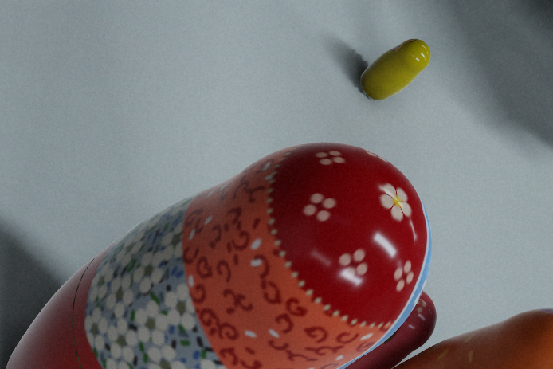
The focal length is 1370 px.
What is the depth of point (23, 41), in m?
0.395
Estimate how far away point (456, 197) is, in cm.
48.6
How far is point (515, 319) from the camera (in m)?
0.353
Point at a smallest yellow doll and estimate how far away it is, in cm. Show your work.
Position in the image: (384, 81)
Endpoints: (364, 91), (428, 46)
Size in pixels = √((428 − 364)² + (91 − 46)²) = 78 px
True size ≈ 2.8 cm
Distance = focal length × true size ÷ size in pixels = 1370 × 2.8 ÷ 78 = 49.2 cm
